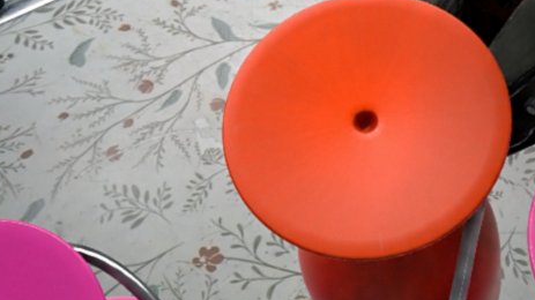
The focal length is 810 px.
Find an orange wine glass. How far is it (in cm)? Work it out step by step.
Position in the image: (391, 117)
Edge pixels: (223, 121), (475, 211)
Span in pixels = sqrt((475 - 223)^2 + (211 - 121)^2) = 268 px
Physical span ≈ 7.0 cm
Depth = focal length * physical span / span in pixels = 810 * 7.0 / 268 = 21.2 cm
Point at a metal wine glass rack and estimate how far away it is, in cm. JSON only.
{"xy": [111, 269], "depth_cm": 21.7}
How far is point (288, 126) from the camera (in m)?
0.215
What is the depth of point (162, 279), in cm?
53.1
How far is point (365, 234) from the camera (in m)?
0.196
